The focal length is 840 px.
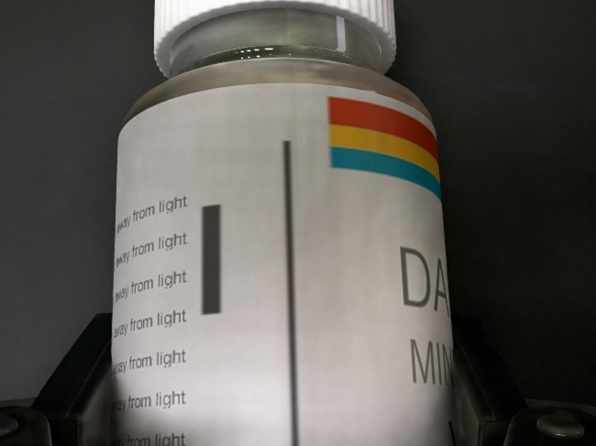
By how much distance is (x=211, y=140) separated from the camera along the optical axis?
110mm

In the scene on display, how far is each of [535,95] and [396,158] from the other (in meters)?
0.071

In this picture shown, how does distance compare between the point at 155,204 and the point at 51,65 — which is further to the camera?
the point at 51,65

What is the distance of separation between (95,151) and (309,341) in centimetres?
8.6

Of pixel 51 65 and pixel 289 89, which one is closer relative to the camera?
pixel 289 89

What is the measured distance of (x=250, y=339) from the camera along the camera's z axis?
10.2cm

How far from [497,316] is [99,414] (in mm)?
85

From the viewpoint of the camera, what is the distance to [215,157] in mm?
110

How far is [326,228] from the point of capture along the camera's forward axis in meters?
0.107

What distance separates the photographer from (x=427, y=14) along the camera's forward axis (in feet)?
0.577

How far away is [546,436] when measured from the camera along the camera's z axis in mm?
91

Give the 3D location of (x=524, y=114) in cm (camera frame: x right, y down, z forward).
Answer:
(4.6, -2.2, 17.3)

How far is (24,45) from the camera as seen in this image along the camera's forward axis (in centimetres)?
17.5

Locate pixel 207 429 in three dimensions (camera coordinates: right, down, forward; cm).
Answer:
(-1.1, 2.5, 10.1)

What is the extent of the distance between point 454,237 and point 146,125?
0.246ft

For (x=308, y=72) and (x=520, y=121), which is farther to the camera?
(x=520, y=121)

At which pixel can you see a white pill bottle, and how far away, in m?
(329, 346), 0.103 m

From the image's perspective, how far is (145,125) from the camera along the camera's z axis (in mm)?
118
